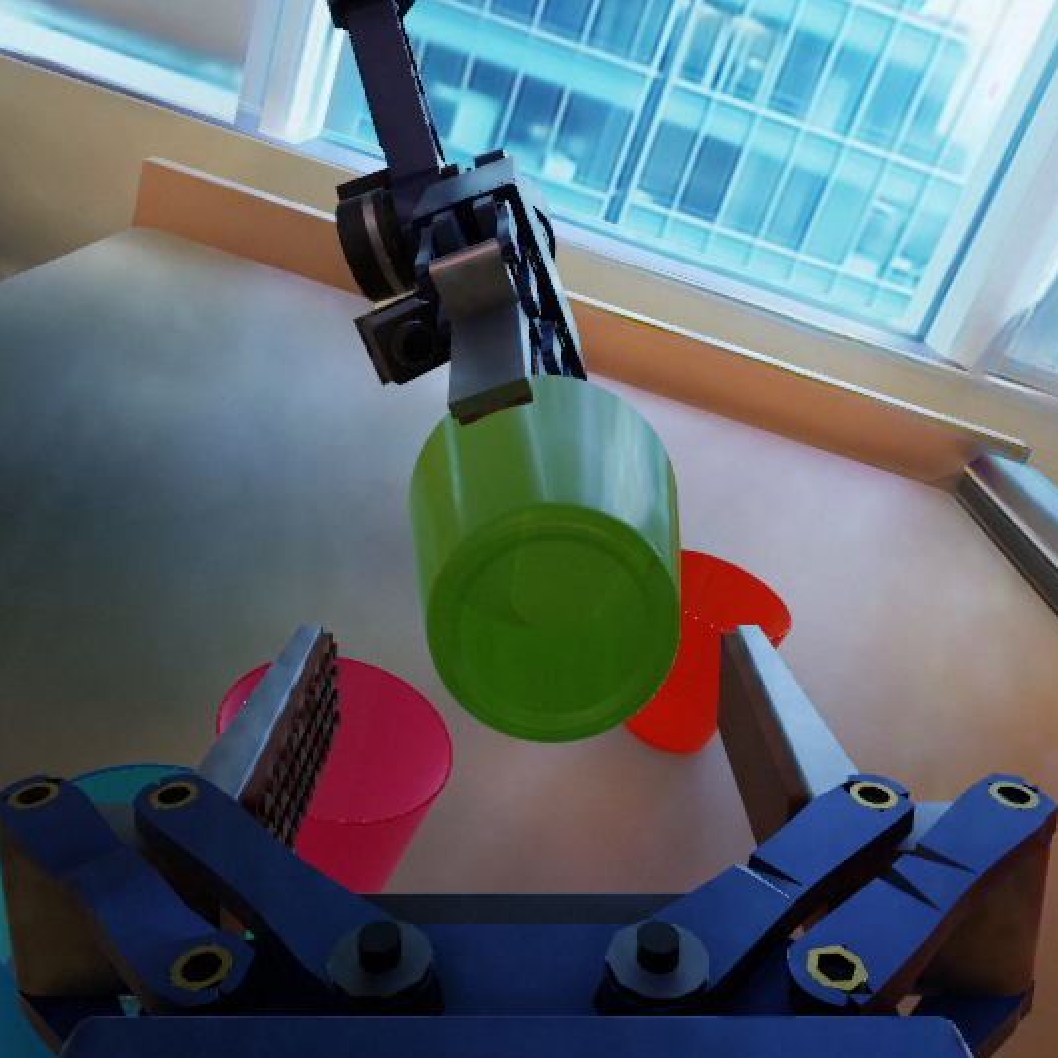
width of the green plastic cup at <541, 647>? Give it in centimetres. 6 centimetres
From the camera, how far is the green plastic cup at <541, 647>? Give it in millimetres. 203 millimetres
